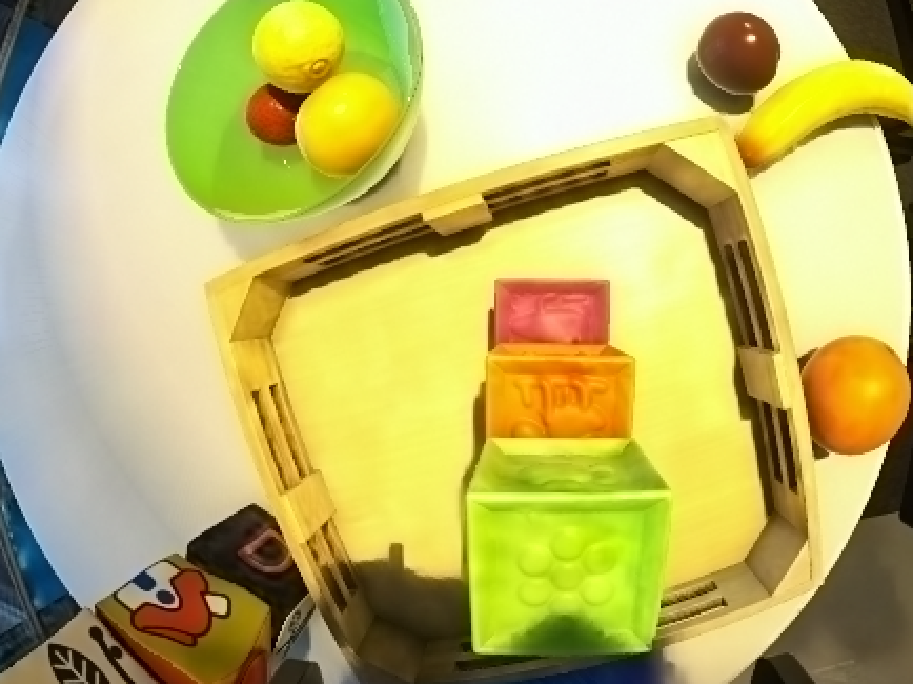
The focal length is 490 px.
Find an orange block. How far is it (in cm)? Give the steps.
Position in the image: (575, 379)
Edge pixels: (486, 391), (634, 391)
Size in pixels = 634 - 486 = 148 px
Actual size ≈ 5.3 cm
Depth = focal length · actual size / size in pixels = 490 · 5.3 / 148 = 17.5 cm
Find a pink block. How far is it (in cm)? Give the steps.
Position in the image: (535, 304)
Edge pixels: (494, 312), (609, 312)
Size in pixels = 609 - 494 = 115 px
Actual size ≈ 5.3 cm
Depth = focal length · actual size / size in pixels = 490 · 5.3 / 115 = 22.6 cm
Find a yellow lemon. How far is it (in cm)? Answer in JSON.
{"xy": [310, 41], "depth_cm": 20.3}
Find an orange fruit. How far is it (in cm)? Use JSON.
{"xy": [874, 384], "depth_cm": 21.0}
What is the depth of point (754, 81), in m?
0.237
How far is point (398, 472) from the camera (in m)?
0.284
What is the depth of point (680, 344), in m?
0.276
